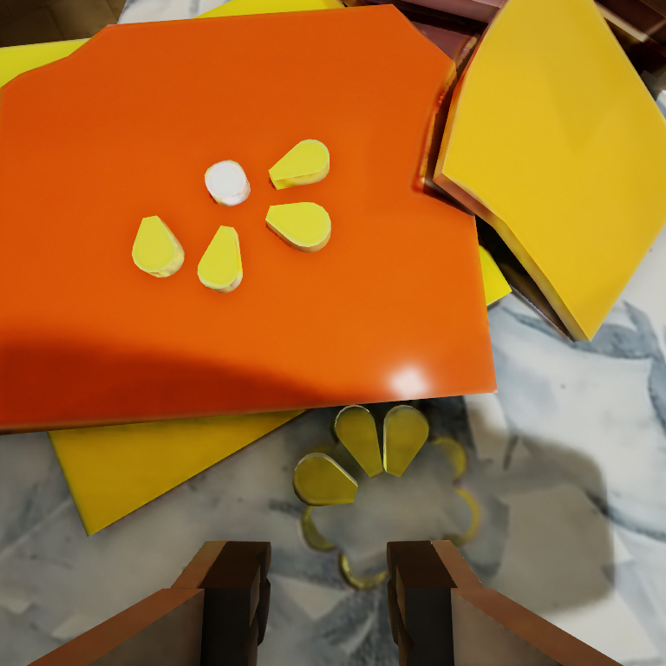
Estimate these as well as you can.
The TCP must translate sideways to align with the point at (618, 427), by 4 inches right.
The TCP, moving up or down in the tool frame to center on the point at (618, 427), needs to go 1 inch up.
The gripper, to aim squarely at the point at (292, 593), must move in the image down.
